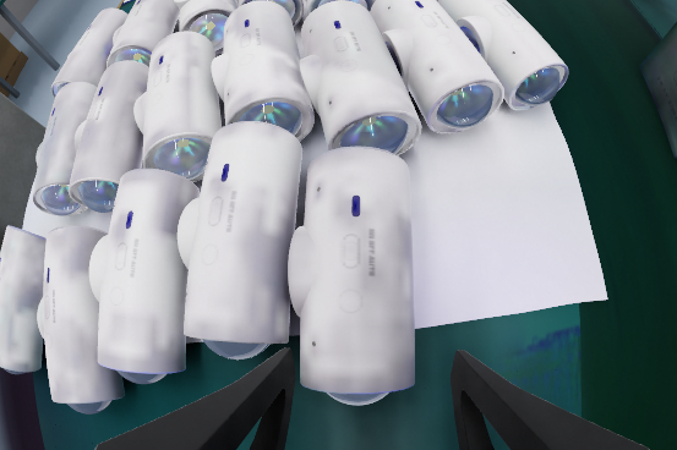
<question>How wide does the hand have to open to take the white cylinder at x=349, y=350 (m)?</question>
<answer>That'd be about 0.049 m.</answer>
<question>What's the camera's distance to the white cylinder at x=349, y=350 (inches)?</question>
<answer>4.3 in or so.</answer>
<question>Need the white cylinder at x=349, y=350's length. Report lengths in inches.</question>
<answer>About 4.0 in, I think.</answer>
